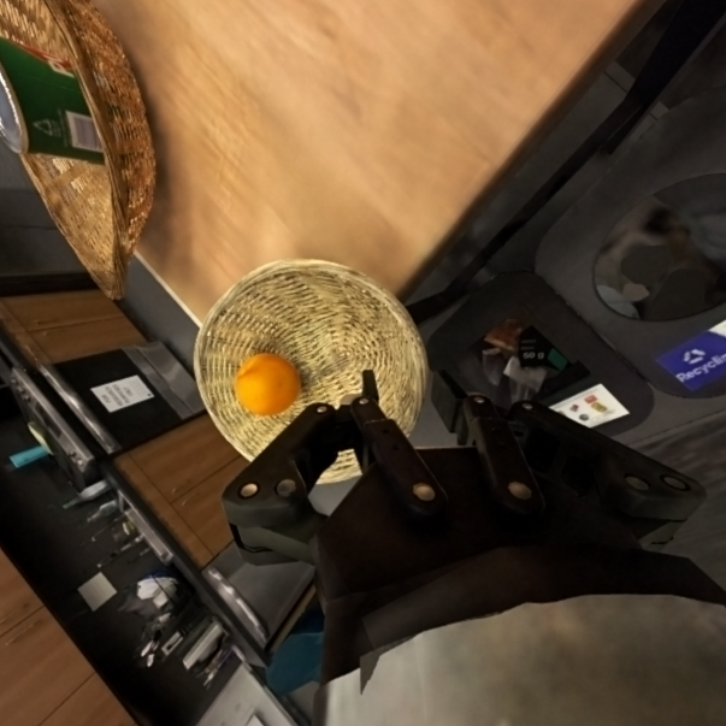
the dark gray recycling bin seen at 697,251 camera distance (millimeters): 682
range to the brown basket seen at 81,55 (millimeters): 199
the orange fruit seen at 266,372 observed depth (millimeters): 219
